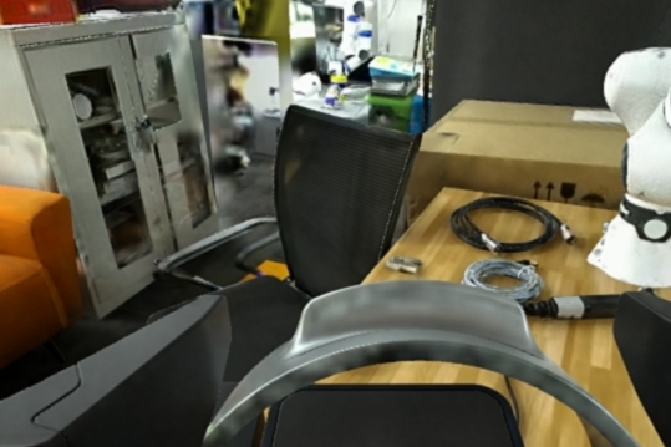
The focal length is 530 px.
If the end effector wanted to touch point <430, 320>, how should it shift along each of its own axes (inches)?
Estimate: 0.1 in to the right, 0.2 in down and 0.3 in forward.
